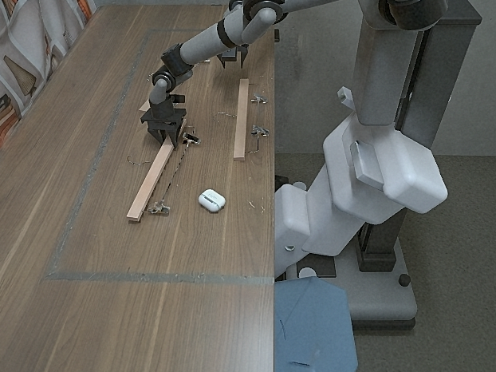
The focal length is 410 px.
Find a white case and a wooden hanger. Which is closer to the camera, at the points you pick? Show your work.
White case: pixel (207, 200), depth: about 95.5 cm
Wooden hanger: pixel (241, 131), depth: about 114.1 cm
Depths: 95.5 < 114.1
Closer: white case
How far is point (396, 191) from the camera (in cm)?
103.7
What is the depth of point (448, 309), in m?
1.673
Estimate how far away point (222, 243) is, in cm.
89.6
